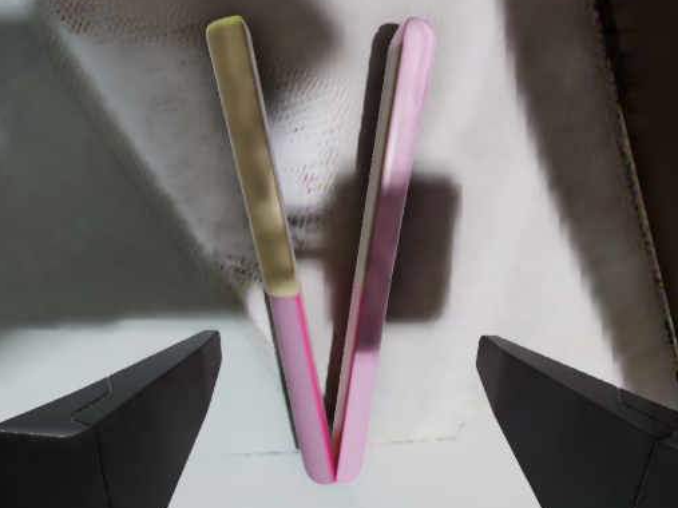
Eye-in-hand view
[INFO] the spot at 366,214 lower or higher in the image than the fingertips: Higher
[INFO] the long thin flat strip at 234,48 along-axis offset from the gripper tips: 1.3 inches
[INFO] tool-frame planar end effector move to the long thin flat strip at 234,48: Left: 1.4 inches; up: 3.3 inches
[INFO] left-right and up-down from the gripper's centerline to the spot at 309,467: Left: 0.5 inches; down: 3.2 inches
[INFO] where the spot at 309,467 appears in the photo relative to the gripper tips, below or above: Below
